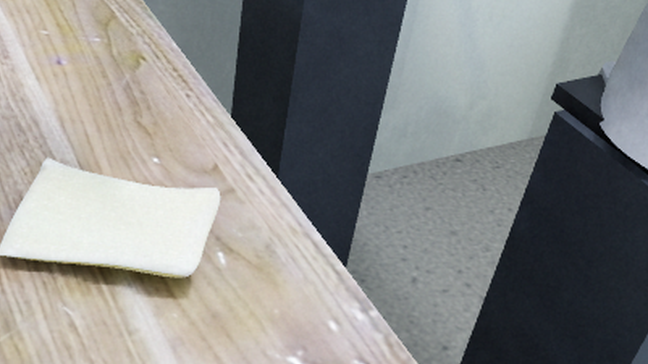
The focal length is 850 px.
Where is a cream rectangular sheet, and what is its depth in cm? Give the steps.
Pixel: (71, 220)
Opposite edges: (19, 205), (206, 239)
Size in the image = √((206 − 19)² + (239 − 205)²) = 190 px
Physical size ≈ 10.2 cm
Distance = focal length × physical size ÷ size in the image = 850 × 10.2 ÷ 190 = 45.6 cm
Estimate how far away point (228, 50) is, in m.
1.618
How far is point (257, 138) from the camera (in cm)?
109.2
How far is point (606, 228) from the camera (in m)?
0.604
